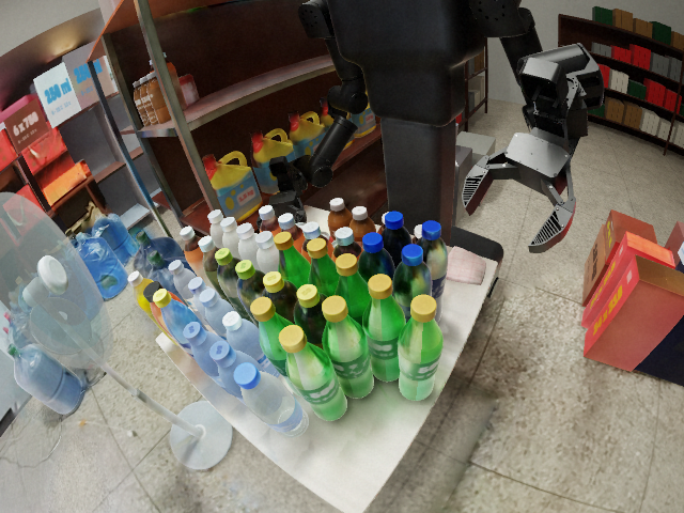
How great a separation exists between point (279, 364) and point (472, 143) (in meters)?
1.71

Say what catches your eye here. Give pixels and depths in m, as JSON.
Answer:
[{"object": "green bottle", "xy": [347, 340], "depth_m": 0.381}, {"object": "blue water jug", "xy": [46, 388], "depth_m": 0.892}, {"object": "red carton", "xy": [633, 327], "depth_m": 0.697}, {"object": "tall water bottle", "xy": [286, 409], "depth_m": 0.389}]

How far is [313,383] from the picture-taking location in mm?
365

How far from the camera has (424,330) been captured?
1.149ft

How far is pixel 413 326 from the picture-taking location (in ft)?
1.17

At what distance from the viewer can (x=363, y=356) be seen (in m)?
0.41

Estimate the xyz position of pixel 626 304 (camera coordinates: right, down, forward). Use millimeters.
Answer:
(934, 156, 678)

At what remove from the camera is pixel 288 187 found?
2.781 ft

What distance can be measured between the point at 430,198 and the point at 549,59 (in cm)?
49.8

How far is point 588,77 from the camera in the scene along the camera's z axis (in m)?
0.27

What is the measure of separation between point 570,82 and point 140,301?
0.82 meters

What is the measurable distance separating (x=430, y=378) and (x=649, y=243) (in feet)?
3.36

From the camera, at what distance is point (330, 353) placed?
395mm

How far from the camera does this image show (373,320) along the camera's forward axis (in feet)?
1.32

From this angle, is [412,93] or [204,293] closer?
[204,293]

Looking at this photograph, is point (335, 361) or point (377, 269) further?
point (377, 269)

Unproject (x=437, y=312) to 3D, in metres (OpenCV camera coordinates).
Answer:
(0.184, 0.108, 0.558)

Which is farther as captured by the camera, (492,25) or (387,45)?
(387,45)
